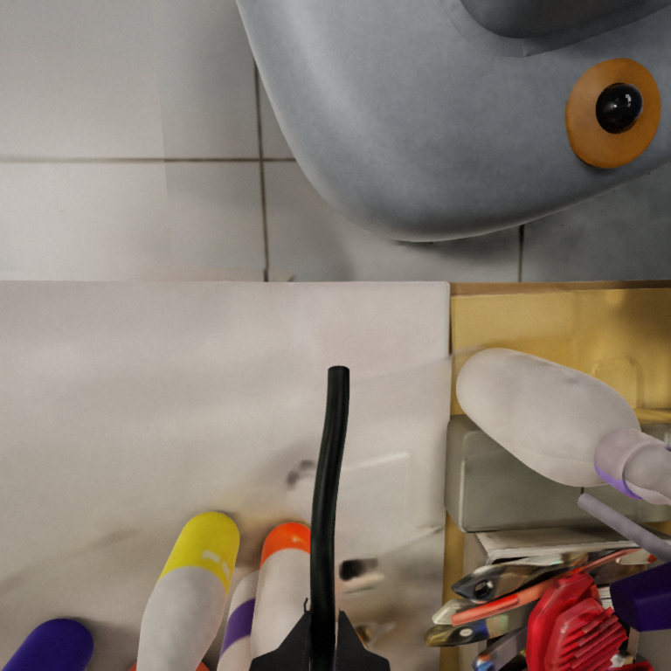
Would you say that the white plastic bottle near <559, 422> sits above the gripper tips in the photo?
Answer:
Yes
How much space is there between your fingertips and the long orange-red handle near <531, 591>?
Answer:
Roughly 24.9 centimeters
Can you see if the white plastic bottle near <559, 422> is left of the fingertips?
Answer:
No
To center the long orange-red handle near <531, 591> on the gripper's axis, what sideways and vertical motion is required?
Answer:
15.4 centimeters right, then 8.1 centimeters down
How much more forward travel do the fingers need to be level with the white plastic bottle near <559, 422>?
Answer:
Roughly 8.4 centimeters
